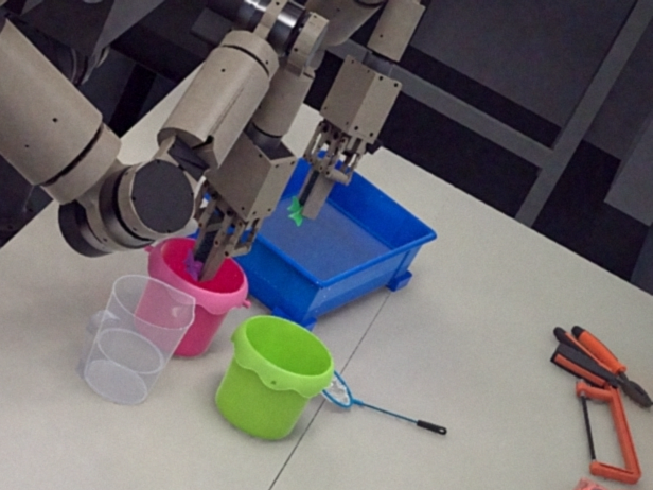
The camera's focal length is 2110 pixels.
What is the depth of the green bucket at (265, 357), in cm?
239.1
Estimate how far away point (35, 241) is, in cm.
244.5
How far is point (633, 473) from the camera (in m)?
2.555
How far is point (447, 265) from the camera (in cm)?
283.1
